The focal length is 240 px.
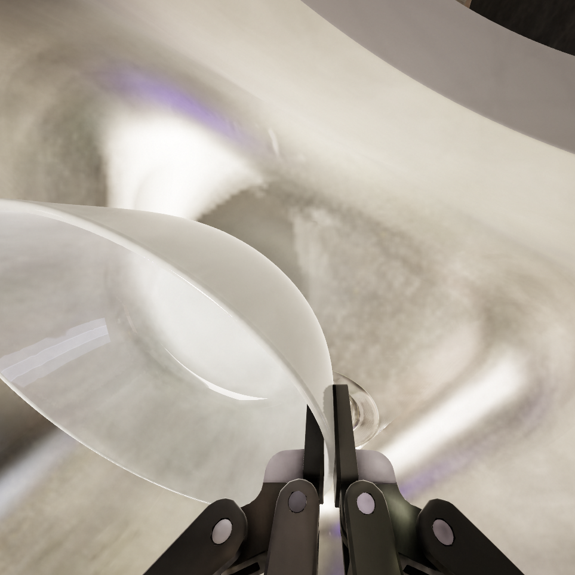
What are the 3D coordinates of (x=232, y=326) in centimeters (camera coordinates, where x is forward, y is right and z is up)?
(15.9, -3.2, -2.7)

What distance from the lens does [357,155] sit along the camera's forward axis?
0.290 ft

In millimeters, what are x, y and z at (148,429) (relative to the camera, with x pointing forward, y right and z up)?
(179, -94, -103)

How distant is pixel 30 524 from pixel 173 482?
0.672 feet

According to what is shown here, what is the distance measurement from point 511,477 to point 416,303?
0.389ft

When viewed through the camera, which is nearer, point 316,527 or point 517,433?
point 316,527

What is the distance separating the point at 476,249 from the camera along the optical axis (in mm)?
103

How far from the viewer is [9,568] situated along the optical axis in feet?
0.736

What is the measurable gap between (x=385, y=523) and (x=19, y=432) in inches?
12.62

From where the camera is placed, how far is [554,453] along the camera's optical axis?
99mm

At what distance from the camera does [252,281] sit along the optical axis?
8.1 centimetres

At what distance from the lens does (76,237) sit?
4.98 inches

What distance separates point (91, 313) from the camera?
170 mm

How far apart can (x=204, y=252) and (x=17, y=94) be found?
131 mm

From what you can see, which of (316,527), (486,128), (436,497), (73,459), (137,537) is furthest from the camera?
(73,459)

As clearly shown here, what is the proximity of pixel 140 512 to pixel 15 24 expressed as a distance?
38.7cm

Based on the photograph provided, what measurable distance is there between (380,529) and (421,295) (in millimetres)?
118

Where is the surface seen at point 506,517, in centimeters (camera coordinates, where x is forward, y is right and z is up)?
(10.6, 12.6, -13.2)

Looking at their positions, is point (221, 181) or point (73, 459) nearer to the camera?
point (221, 181)

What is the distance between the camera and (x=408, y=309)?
0.142 m

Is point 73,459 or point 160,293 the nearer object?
point 160,293

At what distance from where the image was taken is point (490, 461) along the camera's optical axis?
0.128 meters

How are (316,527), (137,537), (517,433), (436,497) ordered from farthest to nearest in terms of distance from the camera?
(137,537)
(436,497)
(517,433)
(316,527)
